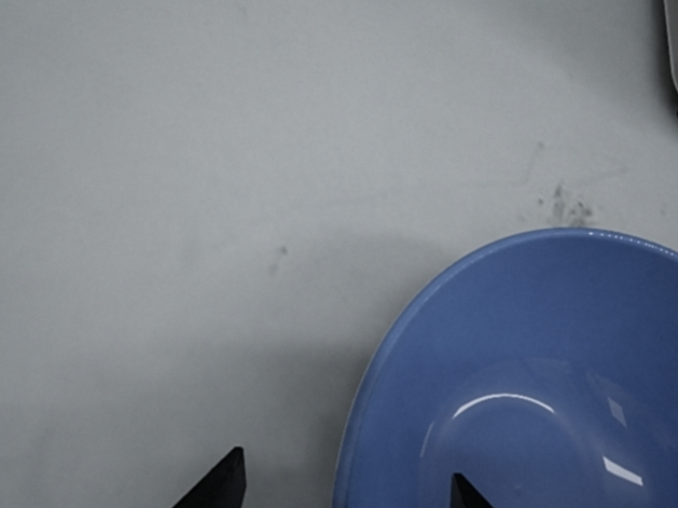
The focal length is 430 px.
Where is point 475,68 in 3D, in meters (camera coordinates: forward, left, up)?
(0.209, -0.069, 0.093)

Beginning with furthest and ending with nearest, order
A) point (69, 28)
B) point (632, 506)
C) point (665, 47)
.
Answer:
1. point (665, 47)
2. point (69, 28)
3. point (632, 506)

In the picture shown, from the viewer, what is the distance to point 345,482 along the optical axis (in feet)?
0.260

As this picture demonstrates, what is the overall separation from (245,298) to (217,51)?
4.46 inches

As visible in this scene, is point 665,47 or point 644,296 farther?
point 665,47

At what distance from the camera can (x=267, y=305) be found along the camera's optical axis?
153 mm

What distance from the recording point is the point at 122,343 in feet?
0.469

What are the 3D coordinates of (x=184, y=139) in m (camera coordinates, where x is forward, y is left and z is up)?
(0.173, 0.060, 0.045)

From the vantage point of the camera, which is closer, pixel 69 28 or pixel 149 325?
pixel 149 325

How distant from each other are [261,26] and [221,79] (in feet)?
0.121

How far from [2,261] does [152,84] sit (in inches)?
3.35

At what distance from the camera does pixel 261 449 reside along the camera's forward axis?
0.137 m

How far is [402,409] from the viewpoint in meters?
0.128

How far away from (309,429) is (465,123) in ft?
0.476

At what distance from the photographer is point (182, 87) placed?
0.595 ft

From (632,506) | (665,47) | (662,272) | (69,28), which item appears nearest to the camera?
(662,272)

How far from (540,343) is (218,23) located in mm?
190

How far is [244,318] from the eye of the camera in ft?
0.494

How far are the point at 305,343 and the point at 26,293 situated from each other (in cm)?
9.0

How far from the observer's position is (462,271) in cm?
9.8

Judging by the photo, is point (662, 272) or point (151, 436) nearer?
point (662, 272)

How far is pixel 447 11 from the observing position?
22.2 centimetres

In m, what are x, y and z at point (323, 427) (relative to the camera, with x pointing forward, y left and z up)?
(0.141, 0.004, -0.055)
